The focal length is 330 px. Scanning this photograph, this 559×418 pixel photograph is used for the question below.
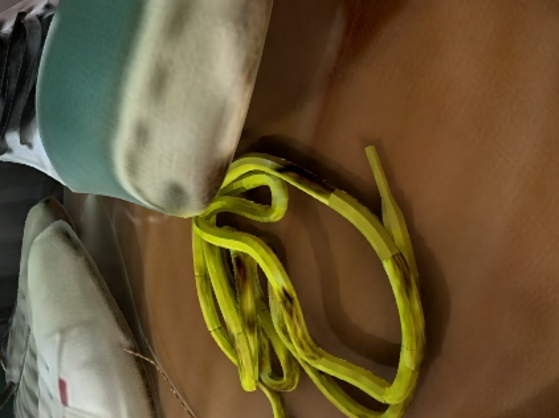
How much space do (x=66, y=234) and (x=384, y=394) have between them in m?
0.182

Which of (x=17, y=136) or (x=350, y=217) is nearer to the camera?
(x=350, y=217)

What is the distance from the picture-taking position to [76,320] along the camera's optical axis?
0.478 ft

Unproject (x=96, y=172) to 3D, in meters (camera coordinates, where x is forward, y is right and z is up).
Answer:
(0.058, -0.037, 0.008)

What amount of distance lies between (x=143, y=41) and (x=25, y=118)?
3.83 inches

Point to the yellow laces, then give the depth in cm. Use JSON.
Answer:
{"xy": [253, 365], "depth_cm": 9.3}

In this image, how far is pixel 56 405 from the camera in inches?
5.46

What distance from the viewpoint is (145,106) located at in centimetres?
4.0

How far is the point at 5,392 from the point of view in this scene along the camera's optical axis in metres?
0.160

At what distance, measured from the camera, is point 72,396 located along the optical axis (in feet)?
0.454

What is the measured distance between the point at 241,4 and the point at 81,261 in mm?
172

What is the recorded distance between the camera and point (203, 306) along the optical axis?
0.107 metres

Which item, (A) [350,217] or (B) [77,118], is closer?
(B) [77,118]

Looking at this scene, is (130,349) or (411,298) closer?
(411,298)

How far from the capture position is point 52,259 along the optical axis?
0.151m

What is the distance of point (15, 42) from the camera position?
9.3cm

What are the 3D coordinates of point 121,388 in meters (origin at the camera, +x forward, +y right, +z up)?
(0.152, -0.092, -0.102)

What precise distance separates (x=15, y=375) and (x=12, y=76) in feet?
0.860

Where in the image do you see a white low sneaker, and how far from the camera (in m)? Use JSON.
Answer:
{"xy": [80, 380], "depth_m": 0.141}
